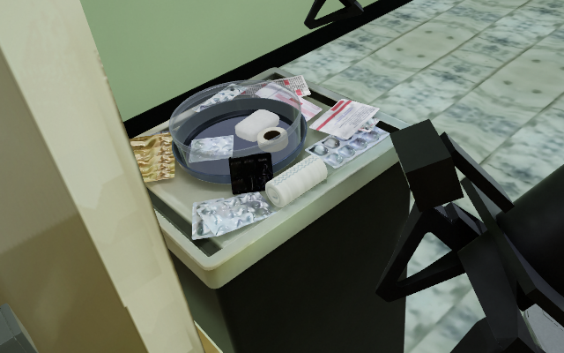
From where the picture was taken, the white rounded block @ (254, 120) is about 0.798 m away.
From the lens, the silver pill strip @ (228, 216) is about 0.654 m away.
Measured from the camera, the black blister strip @ (245, 173) is 0.688 m away.
Comparing the point at (392, 227) and the white bandage roll @ (307, 179), the more distant object is the point at (392, 227).
Seen from the camera, the point at (311, 108) lies further off than the point at (271, 190) by about 0.169 m.
